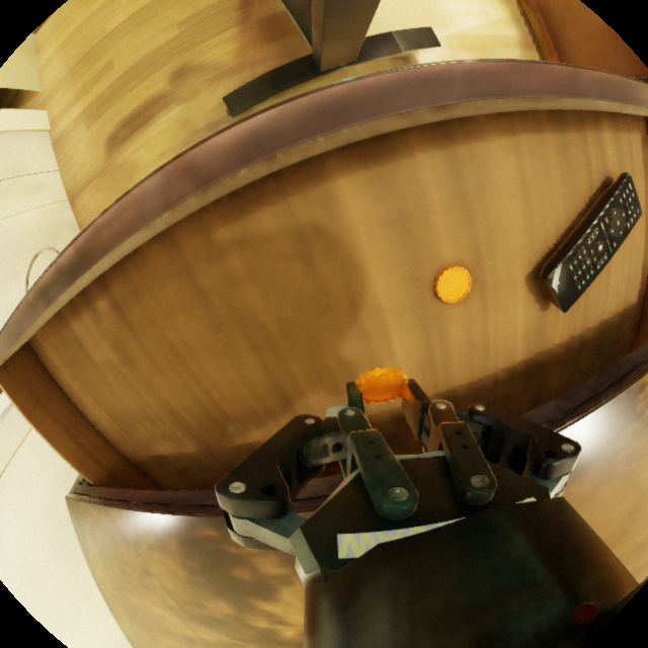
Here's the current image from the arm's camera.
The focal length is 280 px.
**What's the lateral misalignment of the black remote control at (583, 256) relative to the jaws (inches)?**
For the fingers to line up with the black remote control at (583, 256), the hand should shift 7.9 in right.

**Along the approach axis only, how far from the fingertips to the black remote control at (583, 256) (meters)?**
Looking down the gripper's axis, the fingertips are behind the black remote control at (583, 256) by 0.029 m.

